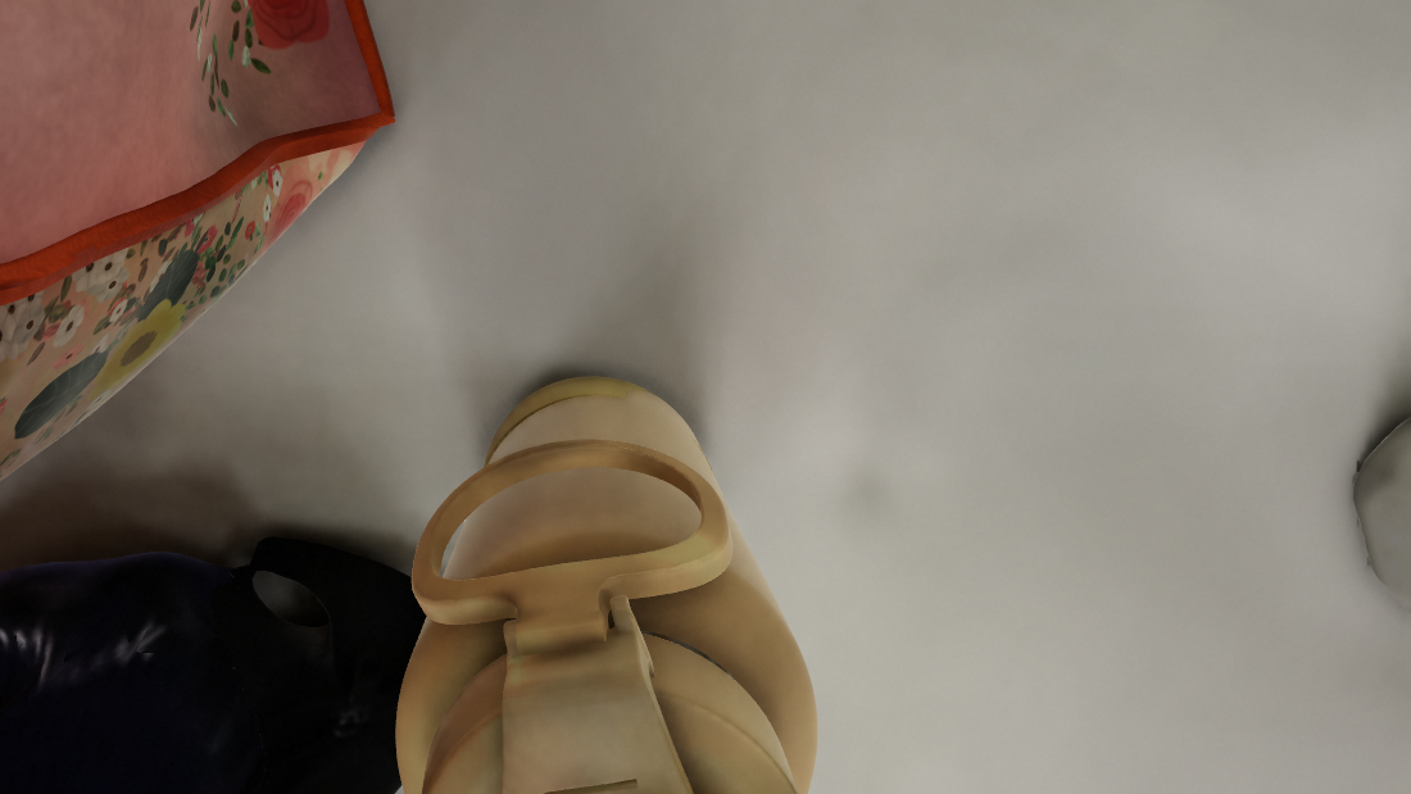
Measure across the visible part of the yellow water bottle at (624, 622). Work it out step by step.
Actual span ≈ 7.6 cm
Edges: (424, 622), (787, 622)
Apparent span = 787 − 424 = 363 px
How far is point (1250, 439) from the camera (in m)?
0.39
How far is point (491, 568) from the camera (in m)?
0.20
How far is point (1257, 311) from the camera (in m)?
0.38
